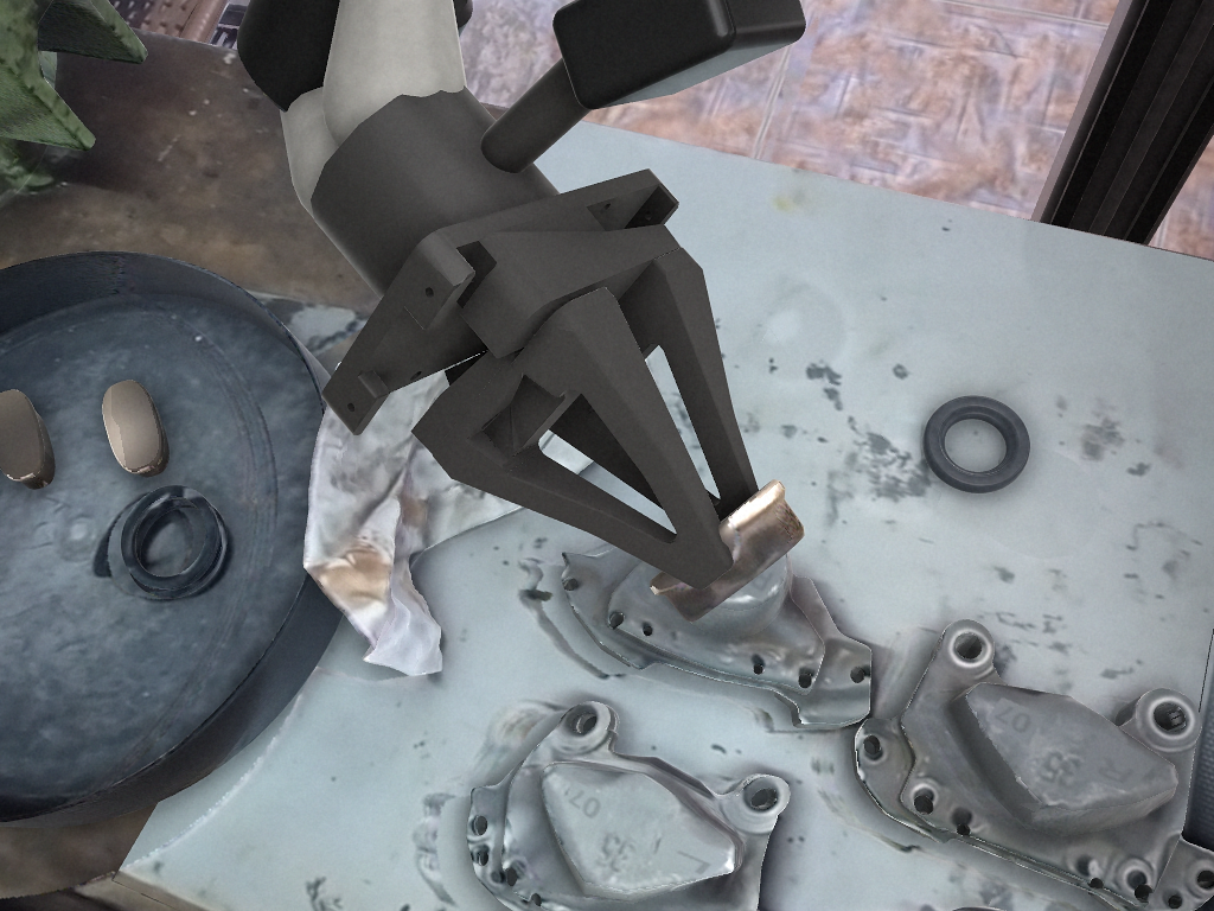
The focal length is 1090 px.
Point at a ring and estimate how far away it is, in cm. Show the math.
Pixel: (132, 562)
Opposite edges: (120, 537), (219, 537)
Size in pixels = 219 - 120 = 99 px
Actual size ≈ 4.6 cm
Distance = focal length · actual size / size in pixels = 1090 · 4.6 / 99 = 50.6 cm
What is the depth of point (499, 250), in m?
0.25
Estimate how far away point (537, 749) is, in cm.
41.8
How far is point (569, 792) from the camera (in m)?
0.39
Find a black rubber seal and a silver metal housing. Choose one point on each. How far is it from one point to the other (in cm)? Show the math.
Black rubber seal: pixel (1010, 428), depth ≈ 47.2 cm
Silver metal housing: pixel (554, 829), depth ≈ 38.4 cm
Offset in the image plane ≈ 24.0 cm
Depth offset = 47.2 - 38.4 = 8.8 cm
Distance = √(offset in the image plane² + depth offset²) = √(24.0² + 8.8²) = 25.6 cm
